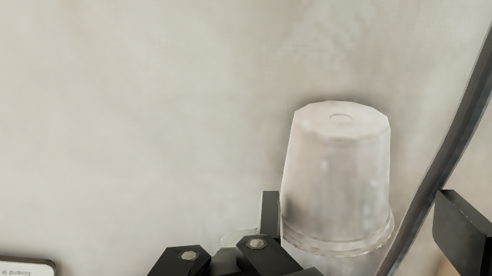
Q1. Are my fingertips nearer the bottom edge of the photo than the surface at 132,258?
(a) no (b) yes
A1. (a)

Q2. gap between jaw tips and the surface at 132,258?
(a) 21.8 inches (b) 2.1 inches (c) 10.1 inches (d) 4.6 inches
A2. (d)

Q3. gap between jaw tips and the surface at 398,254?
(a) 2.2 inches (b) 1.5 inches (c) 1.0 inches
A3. (a)

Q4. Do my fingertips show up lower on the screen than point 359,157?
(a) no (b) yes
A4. (b)

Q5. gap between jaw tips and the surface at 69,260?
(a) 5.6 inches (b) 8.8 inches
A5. (a)

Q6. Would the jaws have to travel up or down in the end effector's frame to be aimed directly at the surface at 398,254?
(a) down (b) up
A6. (a)

